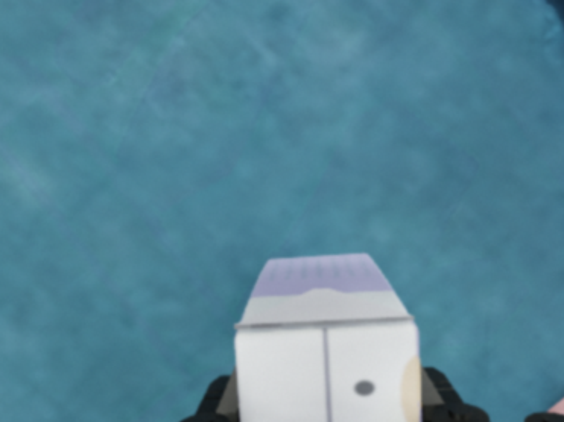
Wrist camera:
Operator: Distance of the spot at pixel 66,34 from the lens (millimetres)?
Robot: Approximately 280 mm.
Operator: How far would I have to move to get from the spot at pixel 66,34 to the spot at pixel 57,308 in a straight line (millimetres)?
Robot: Looks like 155 mm.
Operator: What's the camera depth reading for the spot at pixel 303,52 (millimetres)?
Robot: Estimated at 274 mm.
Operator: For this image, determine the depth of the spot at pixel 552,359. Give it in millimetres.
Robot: About 279 mm from the camera.
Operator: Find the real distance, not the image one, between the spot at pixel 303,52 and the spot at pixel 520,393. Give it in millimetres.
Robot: Close to 235 mm.
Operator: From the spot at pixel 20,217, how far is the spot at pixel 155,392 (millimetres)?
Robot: 128 mm or so.
